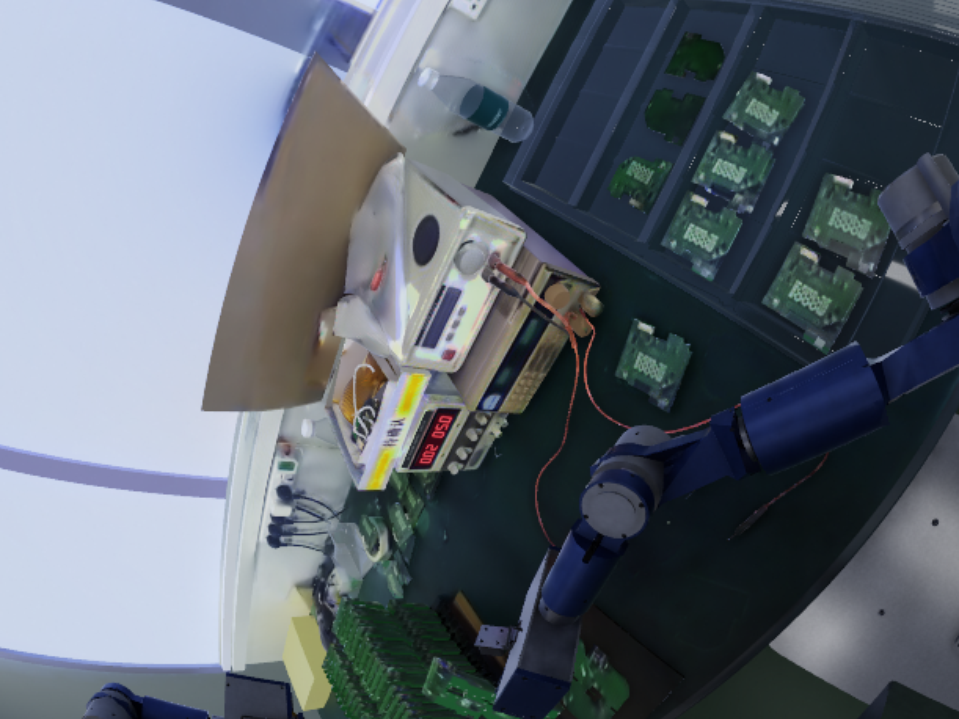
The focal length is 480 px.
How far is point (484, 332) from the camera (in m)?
0.587
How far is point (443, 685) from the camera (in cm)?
41.2
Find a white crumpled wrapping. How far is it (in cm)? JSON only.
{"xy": [386, 305], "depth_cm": 57.5}
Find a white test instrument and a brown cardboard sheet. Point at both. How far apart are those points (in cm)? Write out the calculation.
White test instrument: pixel (470, 253), depth ≈ 50.0 cm
Brown cardboard sheet: pixel (302, 277), depth ≈ 66.6 cm
Difference across the image ≈ 29.0 cm
Depth difference = 66.6 - 50.0 = 16.6 cm
Distance = √(difference across the image² + depth difference²) = √(29.0² + 16.6²) = 33.4 cm
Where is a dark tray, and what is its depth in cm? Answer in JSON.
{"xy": [853, 79], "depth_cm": 39.3}
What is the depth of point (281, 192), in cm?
59.6
